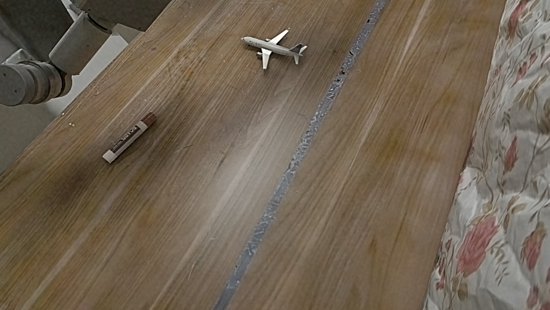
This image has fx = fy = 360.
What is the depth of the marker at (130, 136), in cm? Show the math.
Physical size ~ 9.6 cm
Edge pixels: (105, 160), (144, 123)
Size in pixels = sqrt((144 - 105)**2 + (160 - 123)**2) = 54 px
Distance = focal length * physical size / size in pixels = 360 * 9.6 / 54 = 64.0 cm
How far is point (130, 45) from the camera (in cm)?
82.3
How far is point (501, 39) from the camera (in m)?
0.661
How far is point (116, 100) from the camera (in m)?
0.745
